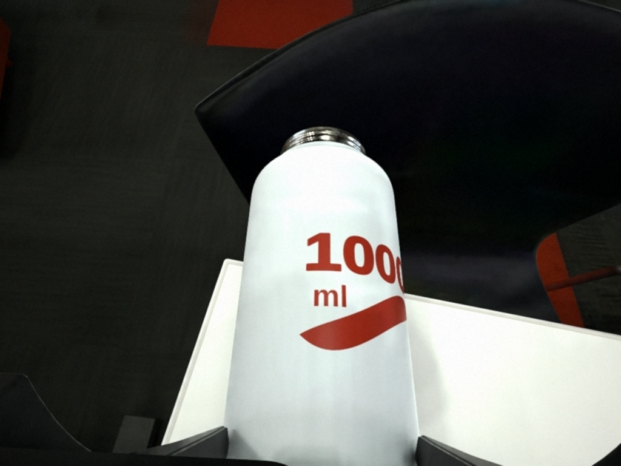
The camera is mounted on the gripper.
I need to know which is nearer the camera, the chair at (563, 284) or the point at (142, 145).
chair at (563, 284)

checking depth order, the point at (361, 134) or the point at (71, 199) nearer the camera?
point at (361, 134)

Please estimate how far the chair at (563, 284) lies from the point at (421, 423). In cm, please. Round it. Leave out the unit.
66

